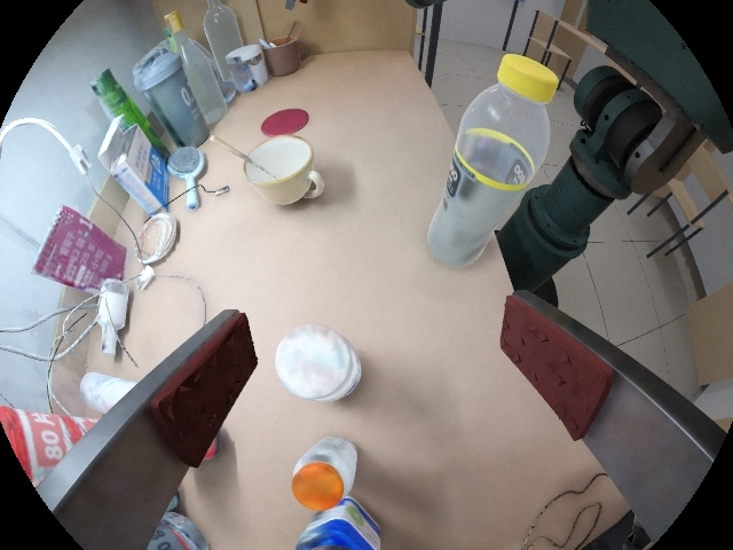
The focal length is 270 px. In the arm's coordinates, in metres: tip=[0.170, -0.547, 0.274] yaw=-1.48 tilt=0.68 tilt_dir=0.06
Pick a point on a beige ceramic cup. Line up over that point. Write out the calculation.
Beige ceramic cup: pixel (272, 155)
Where the gripper would land: (372, 374)
Offset right in the picture: about -0.122 m
Offset up in the picture: about 0.280 m
Picture right, in the arm's axes = (cos(yaw), sin(yaw)) = (cos(-1.48), sin(-1.48)) = (0.091, -0.996)
Picture up, in the arm's axes = (-sin(yaw), cos(yaw)) = (0.996, 0.091)
Move = offset right * picture right + offset up * picture up = -0.122 * (0.091, -0.996) + 0.280 * (0.996, 0.091) = (0.268, 0.147) m
Target = tip + move = (0.170, -0.547) + (0.268, 0.147) = (0.438, -0.400) m
Length of the move = sqrt(0.268^2 + 0.147^2) = 0.306 m
Already lined up (within 0.02 m)? 0.306 >= 0.02, so no
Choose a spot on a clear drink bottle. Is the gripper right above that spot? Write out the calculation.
Clear drink bottle: pixel (496, 163)
Where the gripper would land: (372, 374)
Offset right in the picture: about 0.092 m
Offset up in the picture: about 0.117 m
Picture right, in the arm's axes = (cos(yaw), sin(yaw)) = (cos(-1.48), sin(-1.48)) = (0.091, -0.996)
Picture up, in the arm's axes = (-sin(yaw), cos(yaw)) = (0.996, 0.091)
Move = offset right * picture right + offset up * picture up = 0.092 * (0.091, -0.996) + 0.117 * (0.996, 0.091) = (0.125, -0.081) m
Target = tip + move = (0.170, -0.547) + (0.125, -0.081) = (0.295, -0.628) m
Length of the move = sqrt(0.125^2 + (-0.081)^2) = 0.149 m
Lined up (within 0.02 m)? 0.149 >= 0.02, so no
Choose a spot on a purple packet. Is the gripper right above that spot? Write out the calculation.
Purple packet: pixel (69, 257)
Where the gripper would land: (372, 374)
Offset right in the picture: about -0.400 m
Offset up in the picture: about 0.113 m
Picture right, in the arm's axes = (cos(yaw), sin(yaw)) = (cos(-1.48), sin(-1.48)) = (0.091, -0.996)
Picture up, in the arm's axes = (-sin(yaw), cos(yaw)) = (0.996, 0.091)
Move = offset right * picture right + offset up * picture up = -0.400 * (0.091, -0.996) + 0.113 * (0.996, 0.091) = (0.076, 0.409) m
Target = tip + move = (0.170, -0.547) + (0.076, 0.409) = (0.246, -0.138) m
Length of the move = sqrt(0.076^2 + 0.409^2) = 0.416 m
Lined up (within 0.02 m)? 0.416 >= 0.02, so no
